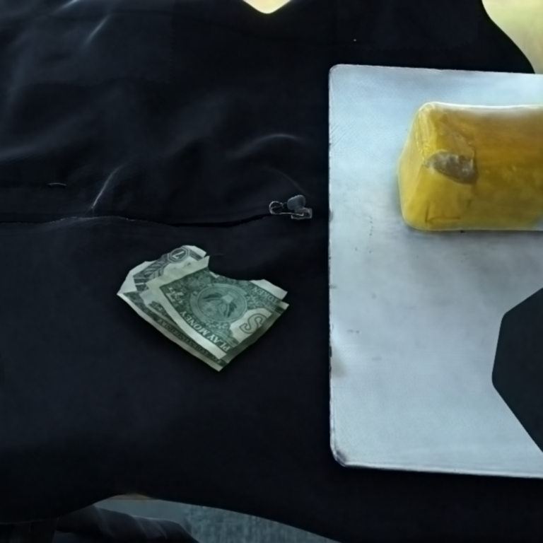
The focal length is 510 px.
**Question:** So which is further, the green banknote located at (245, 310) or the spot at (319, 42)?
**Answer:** The spot at (319, 42)

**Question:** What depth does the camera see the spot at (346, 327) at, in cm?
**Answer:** 28.6 cm

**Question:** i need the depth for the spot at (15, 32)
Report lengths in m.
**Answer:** 0.416 m

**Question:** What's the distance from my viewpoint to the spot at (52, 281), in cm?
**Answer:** 31.1 cm

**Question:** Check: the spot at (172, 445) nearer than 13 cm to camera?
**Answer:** No

